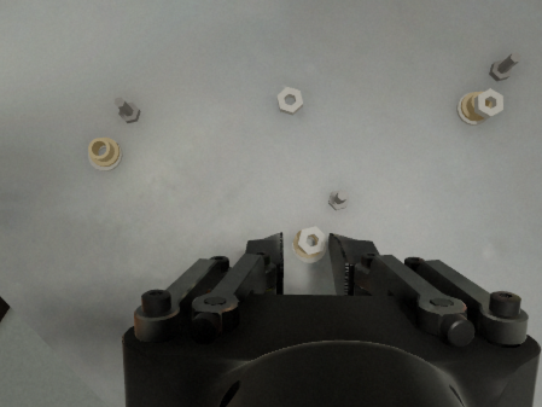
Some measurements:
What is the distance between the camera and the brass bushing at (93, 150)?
Approx. 251 mm

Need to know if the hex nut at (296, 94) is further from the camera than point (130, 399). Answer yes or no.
Yes

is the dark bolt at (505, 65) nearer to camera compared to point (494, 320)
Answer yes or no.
No

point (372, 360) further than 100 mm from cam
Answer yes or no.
No

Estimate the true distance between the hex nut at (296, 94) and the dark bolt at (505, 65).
Approx. 98 mm

